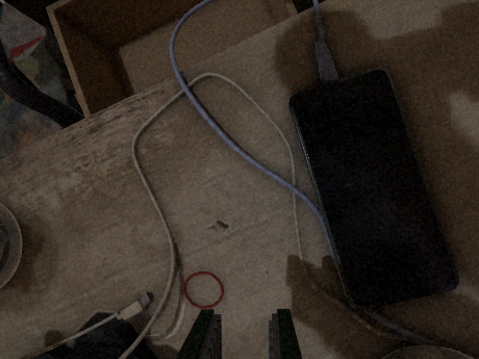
Q: How wide is the black phone, for grasping purposes, in inches? A rough figure will do.
A: 3 inches
Q: how long the black phone is, in inches? A rough figure will do.
A: 7 inches
Q: Give the depth of the black phone relative to the camera. (Unit: inches) A rough figure will do.
A: 7 inches
